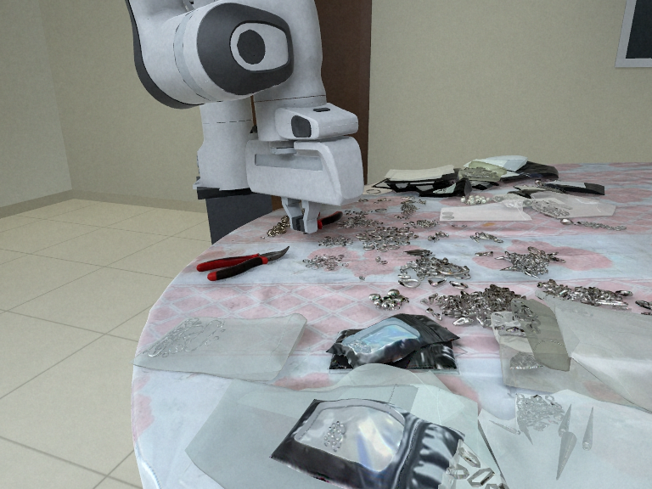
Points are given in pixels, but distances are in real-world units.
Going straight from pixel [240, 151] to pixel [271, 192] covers 424 millimetres.
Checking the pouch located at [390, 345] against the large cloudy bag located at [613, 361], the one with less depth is the large cloudy bag.
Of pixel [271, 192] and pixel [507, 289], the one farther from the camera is pixel [271, 192].
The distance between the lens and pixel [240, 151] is 1029 millimetres.
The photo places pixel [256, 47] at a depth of 481 millimetres.
